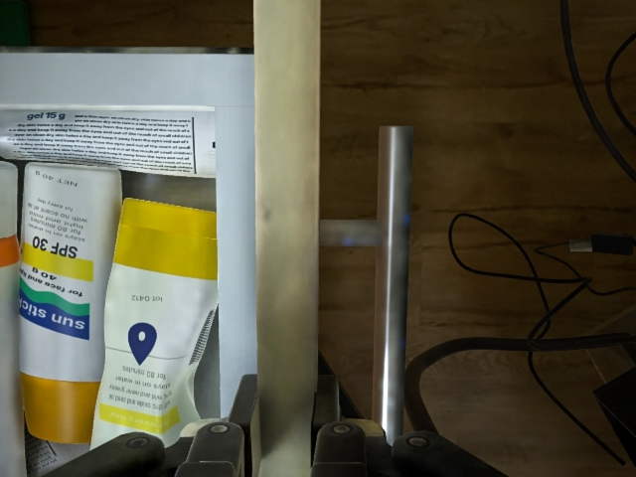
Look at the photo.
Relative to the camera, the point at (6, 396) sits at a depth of 25 cm.
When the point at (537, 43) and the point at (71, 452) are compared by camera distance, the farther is the point at (537, 43).
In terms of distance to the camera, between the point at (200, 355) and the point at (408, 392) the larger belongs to the point at (408, 392).
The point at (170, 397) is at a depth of 23 cm.
